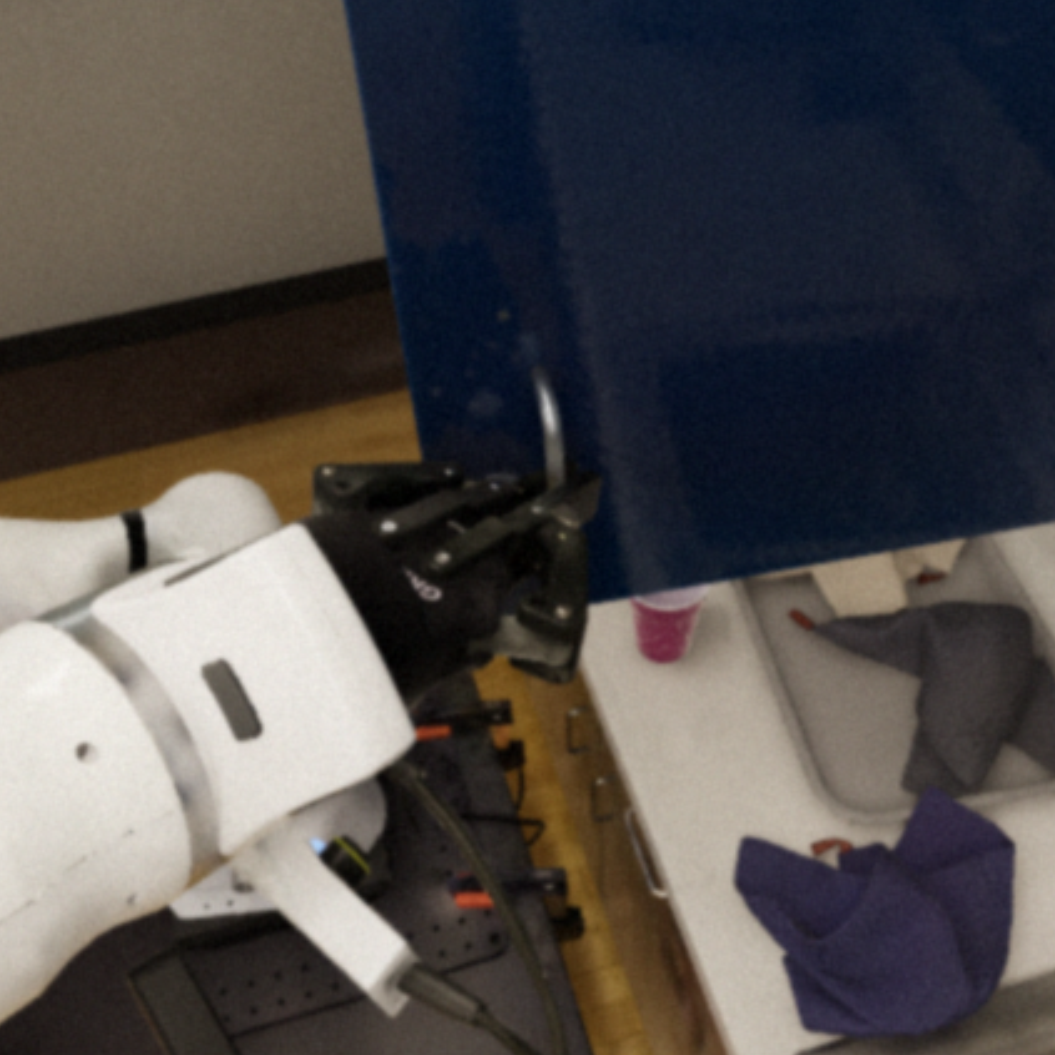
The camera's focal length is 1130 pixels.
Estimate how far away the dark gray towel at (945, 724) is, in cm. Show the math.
Actual size: about 20.2 cm
Edges: (940, 603), (949, 795)
Apparent size = sqrt((949 - 940)^2 + (795 - 603)^2) = 192 px
Depth = focal length * actual size / apparent size = 1130 * 20.2 / 192 = 118.9 cm
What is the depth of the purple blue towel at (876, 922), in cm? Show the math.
Actual size: about 21.2 cm
Edges: (783, 948), (1012, 886)
Apparent size = sqrt((1012 - 783)^2 + (948 - 886)^2) = 237 px
Depth = focal length * actual size / apparent size = 1130 * 21.2 / 237 = 101.1 cm
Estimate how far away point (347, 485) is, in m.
0.425
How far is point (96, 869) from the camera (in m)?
0.273
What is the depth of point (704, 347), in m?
0.449
